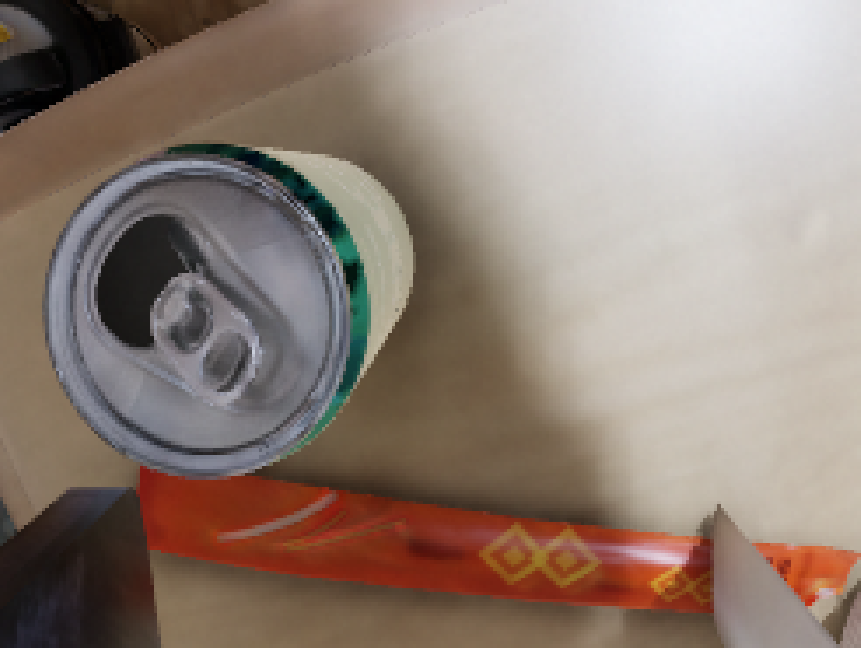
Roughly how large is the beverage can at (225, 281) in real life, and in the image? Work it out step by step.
True size ≈ 6.2 cm
Edge pixels: (118, 451), (306, 154)
Apparent size = √((306 − 118)² + (451 − 154)²) = 352 px
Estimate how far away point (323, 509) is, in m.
0.24
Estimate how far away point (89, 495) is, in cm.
8.1
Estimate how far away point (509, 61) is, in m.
0.23
